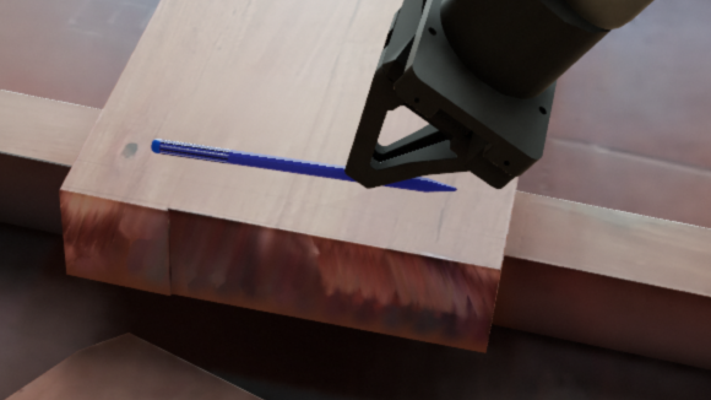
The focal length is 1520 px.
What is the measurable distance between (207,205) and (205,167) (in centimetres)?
2.8

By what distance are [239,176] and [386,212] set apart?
75mm

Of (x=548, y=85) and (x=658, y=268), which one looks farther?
(x=658, y=268)

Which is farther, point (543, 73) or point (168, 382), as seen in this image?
point (168, 382)

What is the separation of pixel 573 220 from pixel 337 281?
15.7 cm

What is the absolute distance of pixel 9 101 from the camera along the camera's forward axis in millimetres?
866

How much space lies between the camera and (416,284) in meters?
0.723

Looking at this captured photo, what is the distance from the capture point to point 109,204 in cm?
72.7

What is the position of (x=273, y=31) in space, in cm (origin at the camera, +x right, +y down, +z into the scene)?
(-4.5, -9.3, 83.5)

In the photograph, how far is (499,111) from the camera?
0.602 m

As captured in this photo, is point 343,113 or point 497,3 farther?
point 343,113

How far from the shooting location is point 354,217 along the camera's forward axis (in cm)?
72.7

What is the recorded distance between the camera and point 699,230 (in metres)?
0.821

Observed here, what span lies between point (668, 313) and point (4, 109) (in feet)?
1.264

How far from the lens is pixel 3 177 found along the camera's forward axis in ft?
2.768

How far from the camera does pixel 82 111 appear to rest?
0.864 metres

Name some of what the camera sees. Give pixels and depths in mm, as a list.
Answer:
- blue pen [211,152]: 698 mm

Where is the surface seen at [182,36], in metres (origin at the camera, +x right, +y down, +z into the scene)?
(-0.094, -0.089, 0.826)
